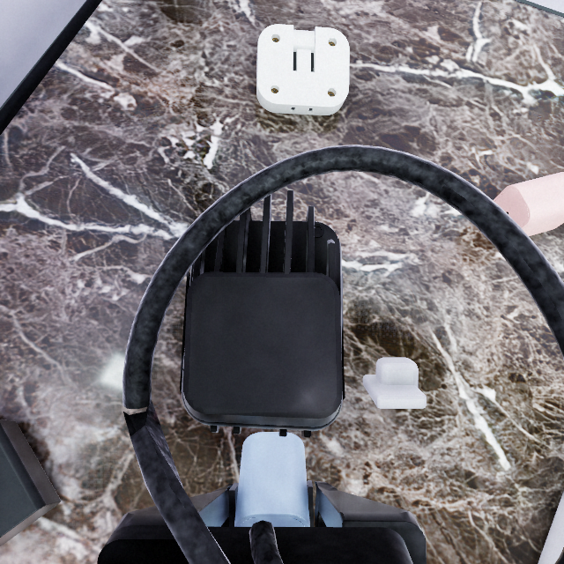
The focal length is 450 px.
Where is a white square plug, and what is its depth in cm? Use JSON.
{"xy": [319, 75], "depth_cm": 31.8}
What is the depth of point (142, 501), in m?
0.23
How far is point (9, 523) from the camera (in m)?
0.20
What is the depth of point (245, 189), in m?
0.09
